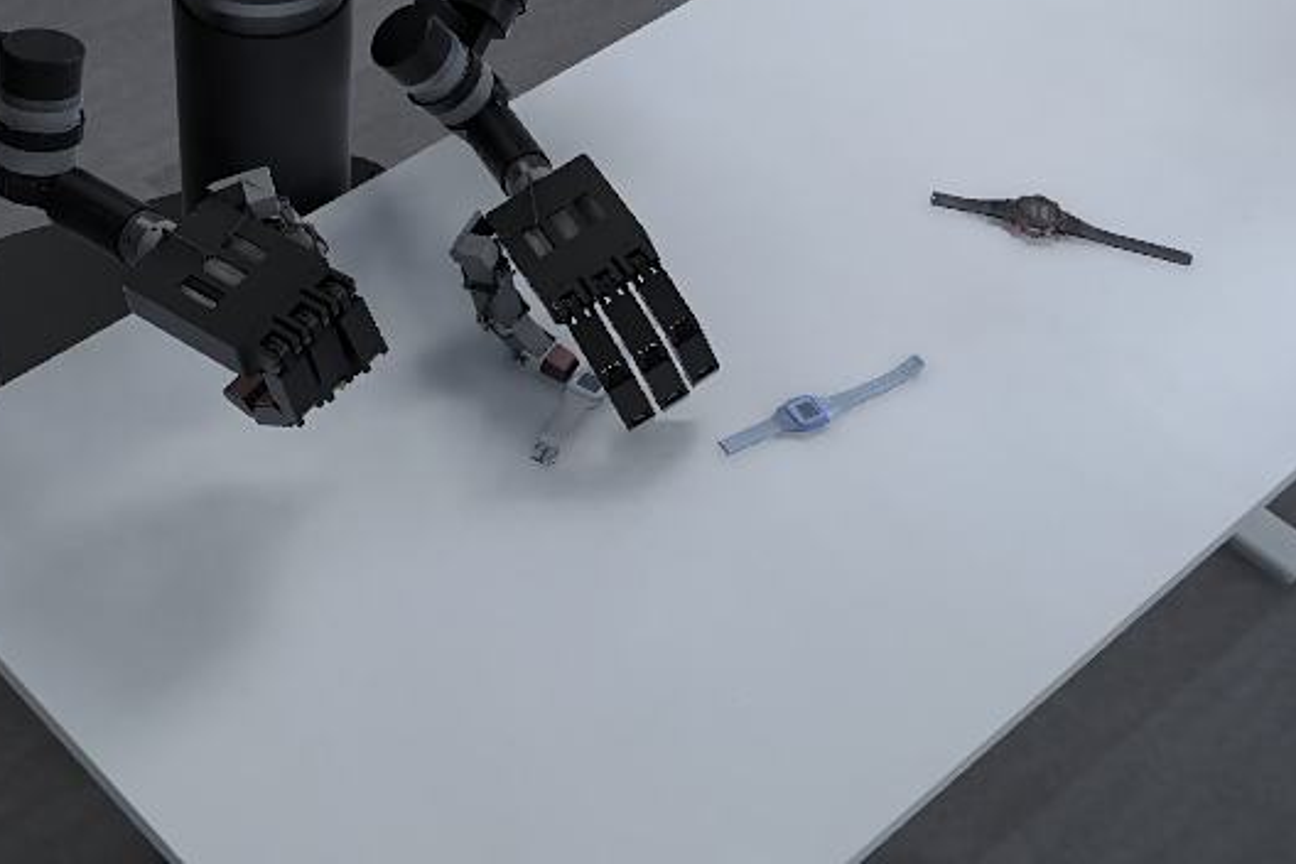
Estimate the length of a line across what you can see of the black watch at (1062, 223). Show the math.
True span ≈ 20.4 cm
Endpoints: (981, 198), (1190, 264)
Span in pixels = √((1190 - 981)² + (264 - 198)²) = 219 px
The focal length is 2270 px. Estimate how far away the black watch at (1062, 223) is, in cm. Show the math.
Depth = focal length × true span / span in pixels = 2270 × 20.4 / 219 = 211.5 cm
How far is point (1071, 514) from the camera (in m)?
1.947
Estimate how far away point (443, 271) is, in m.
2.126
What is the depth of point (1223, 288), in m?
2.153
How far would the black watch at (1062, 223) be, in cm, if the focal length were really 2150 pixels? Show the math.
Depth = focal length × true span / span in pixels = 2150 × 20.4 / 219 = 200.3 cm
